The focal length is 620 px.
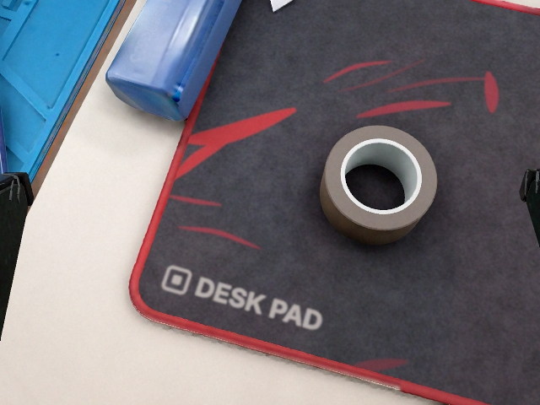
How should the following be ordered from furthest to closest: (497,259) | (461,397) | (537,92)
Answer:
1. (537,92)
2. (497,259)
3. (461,397)

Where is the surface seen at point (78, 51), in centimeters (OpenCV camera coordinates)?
(-10.1, -8.0, 32.8)

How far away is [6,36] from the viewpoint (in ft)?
1.076

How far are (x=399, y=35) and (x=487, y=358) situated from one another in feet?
0.542

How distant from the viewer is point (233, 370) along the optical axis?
0.269 metres

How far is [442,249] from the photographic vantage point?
0.931ft

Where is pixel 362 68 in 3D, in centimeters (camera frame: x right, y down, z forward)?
(4.7, -6.8, 31.5)

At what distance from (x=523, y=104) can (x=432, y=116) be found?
0.047 meters

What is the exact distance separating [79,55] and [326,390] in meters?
0.211

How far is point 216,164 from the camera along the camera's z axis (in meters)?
0.296

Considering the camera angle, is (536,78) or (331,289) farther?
(536,78)

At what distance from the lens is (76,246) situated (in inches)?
11.26

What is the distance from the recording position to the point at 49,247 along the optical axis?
286 mm

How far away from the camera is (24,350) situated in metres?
0.270

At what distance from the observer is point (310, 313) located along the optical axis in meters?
0.274

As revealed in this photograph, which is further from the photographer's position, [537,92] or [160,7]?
[537,92]

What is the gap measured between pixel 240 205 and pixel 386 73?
0.102 m
